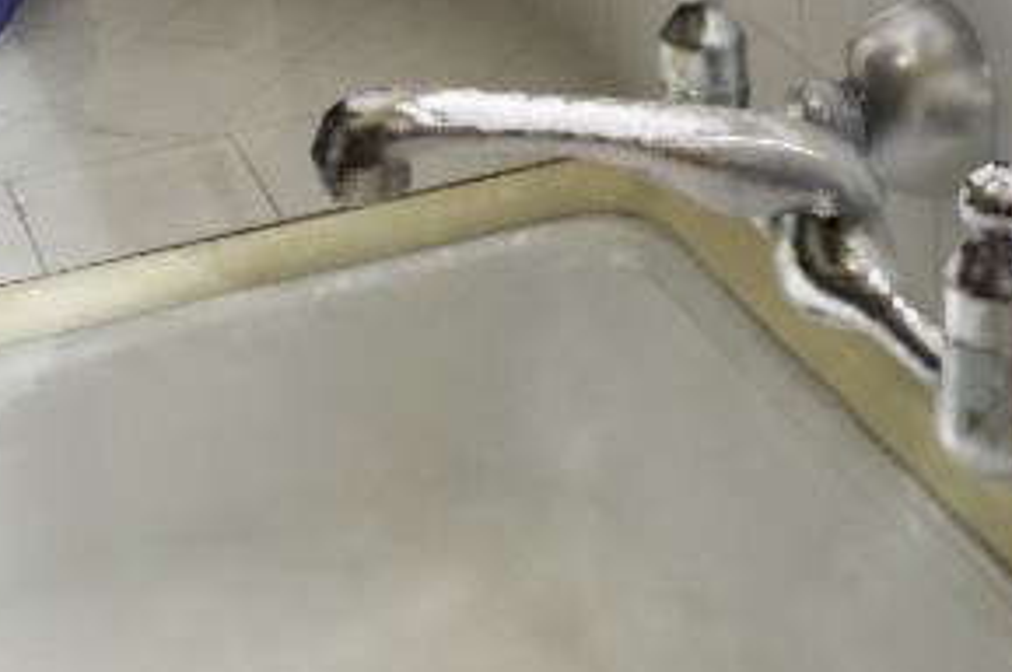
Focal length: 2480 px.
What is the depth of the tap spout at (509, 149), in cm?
73.1
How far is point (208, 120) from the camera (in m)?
1.216
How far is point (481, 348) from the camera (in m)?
1.123
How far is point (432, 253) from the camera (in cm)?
110.7
